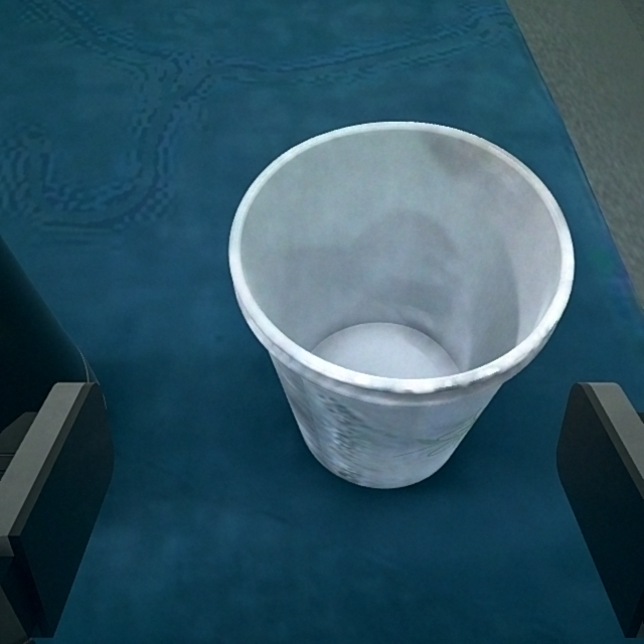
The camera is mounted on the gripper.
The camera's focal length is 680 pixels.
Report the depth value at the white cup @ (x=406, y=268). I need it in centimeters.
Approximately 20.6 centimeters.
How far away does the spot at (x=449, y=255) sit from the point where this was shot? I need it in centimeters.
19.4 centimeters.
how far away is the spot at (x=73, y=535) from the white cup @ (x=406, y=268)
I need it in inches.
roughly 5.0 inches
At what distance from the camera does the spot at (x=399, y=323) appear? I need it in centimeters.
22.7 centimeters.
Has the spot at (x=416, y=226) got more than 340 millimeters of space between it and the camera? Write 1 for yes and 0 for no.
0
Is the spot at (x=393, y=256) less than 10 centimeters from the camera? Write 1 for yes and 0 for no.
0
